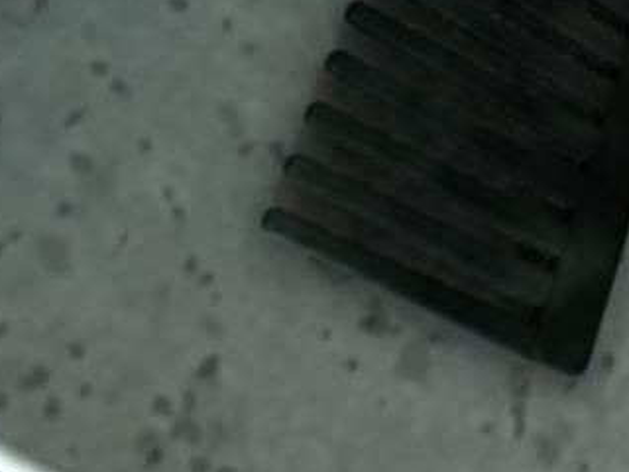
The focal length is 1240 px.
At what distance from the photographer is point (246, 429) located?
7.18 inches

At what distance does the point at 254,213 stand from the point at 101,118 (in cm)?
2.6

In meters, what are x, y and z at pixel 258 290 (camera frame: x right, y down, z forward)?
(-0.008, 0.008, 0.184)

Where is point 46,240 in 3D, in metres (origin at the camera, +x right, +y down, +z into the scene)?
(-0.036, 0.001, 0.172)

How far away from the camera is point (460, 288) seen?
0.651ft

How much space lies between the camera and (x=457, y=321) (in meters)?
0.193

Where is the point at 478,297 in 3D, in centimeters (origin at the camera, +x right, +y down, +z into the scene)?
(2.6, 1.0, 19.5)

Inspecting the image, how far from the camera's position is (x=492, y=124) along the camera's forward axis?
203 mm

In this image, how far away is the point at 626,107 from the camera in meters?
0.208

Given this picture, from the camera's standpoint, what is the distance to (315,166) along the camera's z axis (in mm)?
184

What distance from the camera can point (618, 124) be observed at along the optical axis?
0.680ft

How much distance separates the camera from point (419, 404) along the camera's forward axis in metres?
0.194

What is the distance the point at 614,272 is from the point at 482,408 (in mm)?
32

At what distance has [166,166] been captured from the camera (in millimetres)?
180
